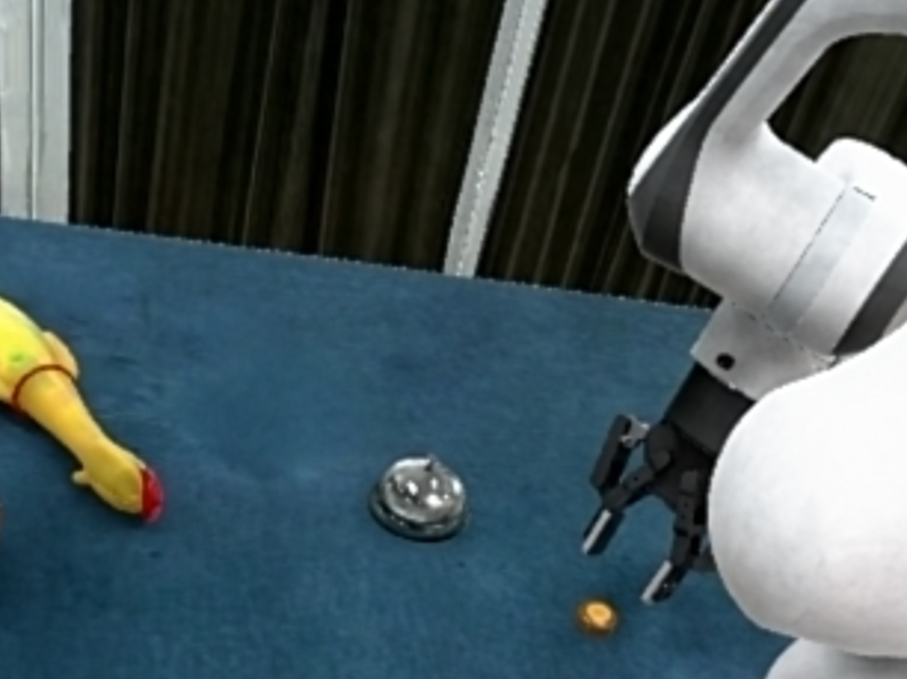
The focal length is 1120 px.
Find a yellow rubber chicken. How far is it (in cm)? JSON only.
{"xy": [10, 372], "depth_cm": 81.8}
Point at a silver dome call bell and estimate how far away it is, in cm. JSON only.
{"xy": [407, 499], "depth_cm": 86.4}
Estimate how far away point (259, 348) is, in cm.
101.8
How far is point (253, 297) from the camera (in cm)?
108.4
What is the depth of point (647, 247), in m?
0.679
